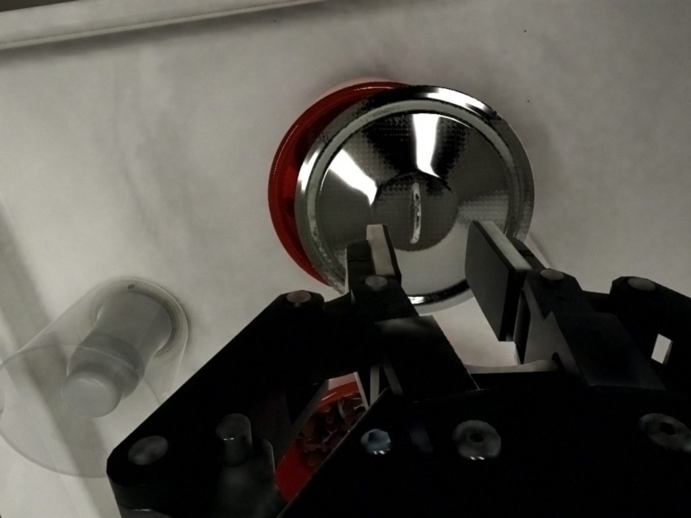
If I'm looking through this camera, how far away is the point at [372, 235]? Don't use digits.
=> fifteen centimetres
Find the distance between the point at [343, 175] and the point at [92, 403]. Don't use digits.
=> seventeen centimetres
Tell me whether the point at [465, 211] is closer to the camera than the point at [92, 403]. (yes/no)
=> yes
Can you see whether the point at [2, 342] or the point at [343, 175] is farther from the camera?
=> the point at [2, 342]
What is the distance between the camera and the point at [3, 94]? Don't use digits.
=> twenty-seven centimetres
